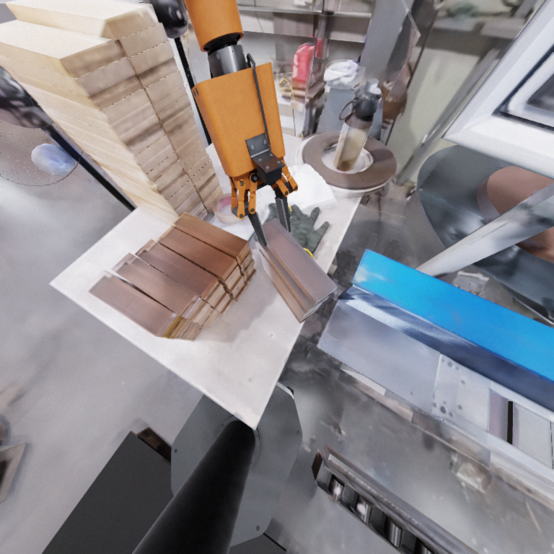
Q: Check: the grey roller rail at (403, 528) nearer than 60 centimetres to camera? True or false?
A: true
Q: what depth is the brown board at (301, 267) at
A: 28.2 centimetres
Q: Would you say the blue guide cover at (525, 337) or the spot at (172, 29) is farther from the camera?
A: the spot at (172, 29)
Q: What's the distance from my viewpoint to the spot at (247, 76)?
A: 16.6 centimetres
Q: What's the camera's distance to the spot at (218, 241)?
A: 35.4 centimetres
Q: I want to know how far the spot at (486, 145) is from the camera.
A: 25.2 centimetres
